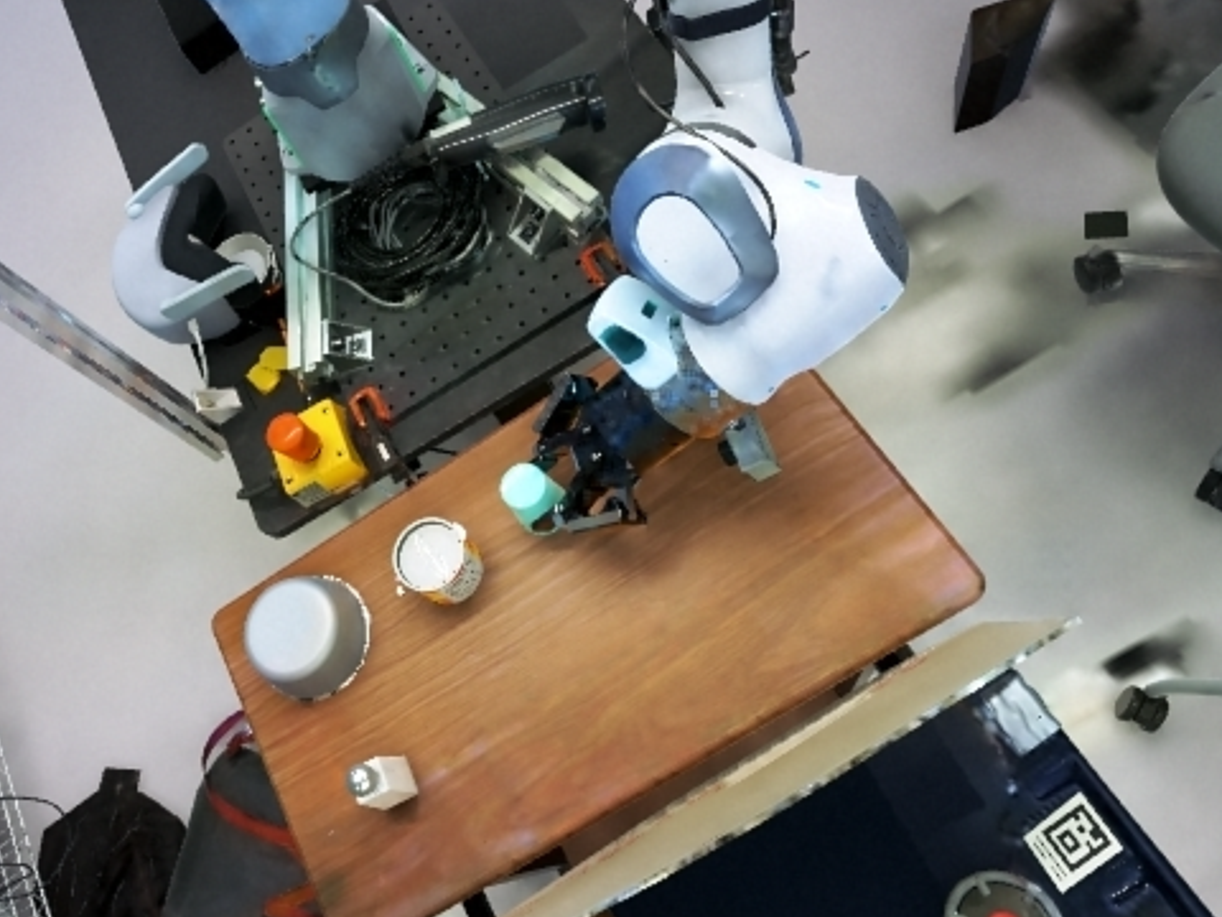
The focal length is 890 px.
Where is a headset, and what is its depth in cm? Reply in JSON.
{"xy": [174, 294], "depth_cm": 93.1}
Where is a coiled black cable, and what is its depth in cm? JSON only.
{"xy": [372, 273], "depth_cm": 89.3}
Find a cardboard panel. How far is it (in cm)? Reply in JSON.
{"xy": [691, 839], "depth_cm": 57.9}
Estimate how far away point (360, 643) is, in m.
0.81
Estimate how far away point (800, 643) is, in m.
0.70
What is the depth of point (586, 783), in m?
0.72
